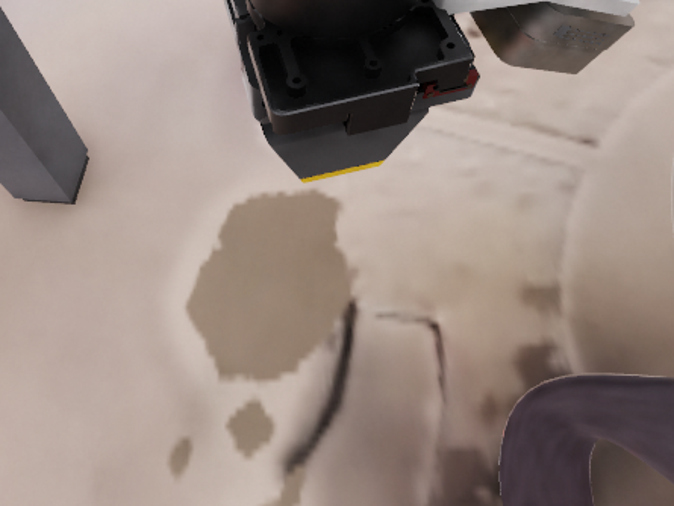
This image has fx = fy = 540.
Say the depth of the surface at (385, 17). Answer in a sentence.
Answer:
The surface at (385, 17) sits 15.9 centimetres from the camera.
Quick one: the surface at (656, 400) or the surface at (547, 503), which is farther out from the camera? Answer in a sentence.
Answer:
Of the two, the surface at (547, 503) and the surface at (656, 400), the farther is the surface at (547, 503).
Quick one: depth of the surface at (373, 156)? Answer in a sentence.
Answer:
From where the picture was taken, the surface at (373, 156) is about 22.2 centimetres away.
